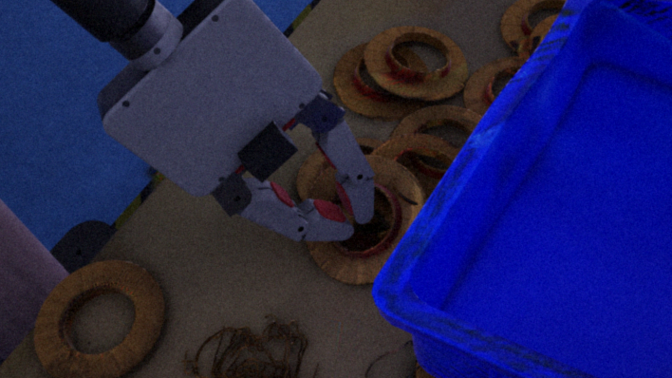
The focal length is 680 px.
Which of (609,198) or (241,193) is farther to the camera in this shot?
(609,198)

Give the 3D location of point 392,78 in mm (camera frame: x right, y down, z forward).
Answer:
(68, -134, 826)

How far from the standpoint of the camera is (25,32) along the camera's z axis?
2158 mm

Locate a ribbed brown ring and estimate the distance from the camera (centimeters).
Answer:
(64, 298), 70.6 centimeters

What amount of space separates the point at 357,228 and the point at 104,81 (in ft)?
4.91

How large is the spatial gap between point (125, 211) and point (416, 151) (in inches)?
46.93

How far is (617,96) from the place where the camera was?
2.477 feet

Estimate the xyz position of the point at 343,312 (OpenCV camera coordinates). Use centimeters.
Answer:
(0.7, 12.5, 68.9)

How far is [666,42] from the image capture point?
684mm

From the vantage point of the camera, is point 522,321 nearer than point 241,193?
No

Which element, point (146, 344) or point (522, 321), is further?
point (146, 344)

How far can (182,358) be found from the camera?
0.68 m

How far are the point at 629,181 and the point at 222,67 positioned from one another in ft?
1.42

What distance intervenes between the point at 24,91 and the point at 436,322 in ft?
6.14

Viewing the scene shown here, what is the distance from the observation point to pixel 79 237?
1.42m

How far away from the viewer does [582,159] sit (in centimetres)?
71.2

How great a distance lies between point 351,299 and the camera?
2.284 feet

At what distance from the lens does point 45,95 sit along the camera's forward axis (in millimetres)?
2000
